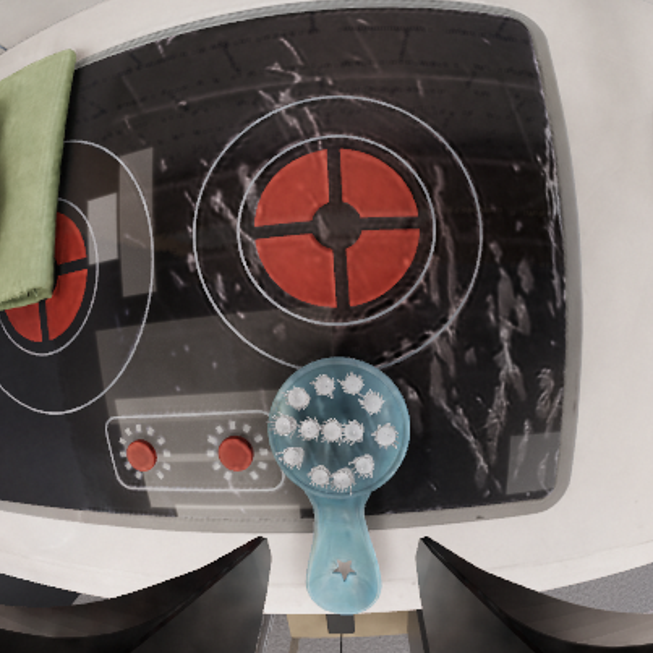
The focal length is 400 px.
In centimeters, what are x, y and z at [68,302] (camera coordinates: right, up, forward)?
(-9.5, 1.3, 13.0)

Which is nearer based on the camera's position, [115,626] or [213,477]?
[115,626]

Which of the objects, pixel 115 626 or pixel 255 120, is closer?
pixel 115 626

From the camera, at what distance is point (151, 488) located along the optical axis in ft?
0.435

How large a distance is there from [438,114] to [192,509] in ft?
0.530

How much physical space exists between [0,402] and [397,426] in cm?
16.6

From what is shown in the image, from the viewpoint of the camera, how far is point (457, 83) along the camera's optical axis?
0.380 ft

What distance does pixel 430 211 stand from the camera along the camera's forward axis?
0.120 metres

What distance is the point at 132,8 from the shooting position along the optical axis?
12.4 cm

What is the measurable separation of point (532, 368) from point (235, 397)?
0.322ft

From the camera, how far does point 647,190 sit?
11.7cm

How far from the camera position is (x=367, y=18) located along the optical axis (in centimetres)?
11.6

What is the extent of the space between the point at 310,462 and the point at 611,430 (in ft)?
0.378

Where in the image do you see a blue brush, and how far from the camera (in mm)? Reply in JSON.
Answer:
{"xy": [316, 426], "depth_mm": 100}

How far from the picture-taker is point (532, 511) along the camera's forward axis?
0.124 meters

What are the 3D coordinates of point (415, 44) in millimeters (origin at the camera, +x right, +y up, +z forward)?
(28, 99, 116)

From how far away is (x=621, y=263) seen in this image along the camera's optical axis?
0.393 feet
